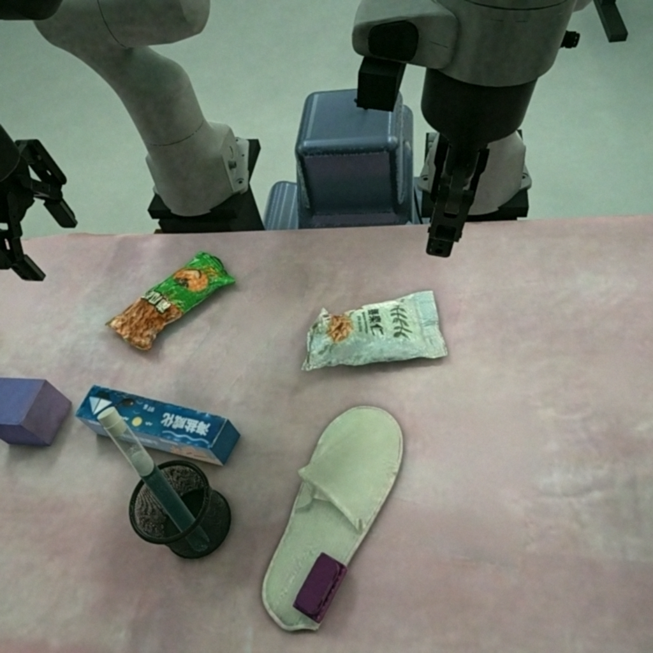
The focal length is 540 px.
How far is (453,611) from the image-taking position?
22.28 inches

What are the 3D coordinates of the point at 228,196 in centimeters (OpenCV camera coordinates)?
(-17.8, -23.8, 97.7)

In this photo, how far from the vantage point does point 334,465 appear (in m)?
0.64

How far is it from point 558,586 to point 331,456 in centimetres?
27.9

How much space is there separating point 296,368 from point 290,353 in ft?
0.09

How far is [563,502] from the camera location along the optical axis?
2.011ft

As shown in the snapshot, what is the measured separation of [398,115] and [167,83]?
0.45 m

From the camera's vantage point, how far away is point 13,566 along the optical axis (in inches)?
26.09

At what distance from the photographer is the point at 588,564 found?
1.880ft

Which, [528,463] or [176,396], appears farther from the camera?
[176,396]

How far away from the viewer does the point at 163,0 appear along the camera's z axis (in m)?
0.69

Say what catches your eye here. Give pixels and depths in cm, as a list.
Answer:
- purple block (329, 571): 56.5 cm
- purple cube (29, 405): 71.1 cm
- capped tube (131, 451): 57.1 cm
- black mesh pen holder (208, 506): 57.5 cm
- white slipper (320, 516): 63.7 cm
- white snack bag (359, 342): 73.2 cm

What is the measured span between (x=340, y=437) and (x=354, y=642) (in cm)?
22.2

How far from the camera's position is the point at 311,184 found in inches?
42.72

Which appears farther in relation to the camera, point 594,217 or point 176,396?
point 594,217

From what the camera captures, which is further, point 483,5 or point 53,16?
point 53,16

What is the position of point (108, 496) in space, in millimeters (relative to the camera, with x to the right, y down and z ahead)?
(-284, 221, 698)

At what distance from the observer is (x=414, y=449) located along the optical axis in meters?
0.67
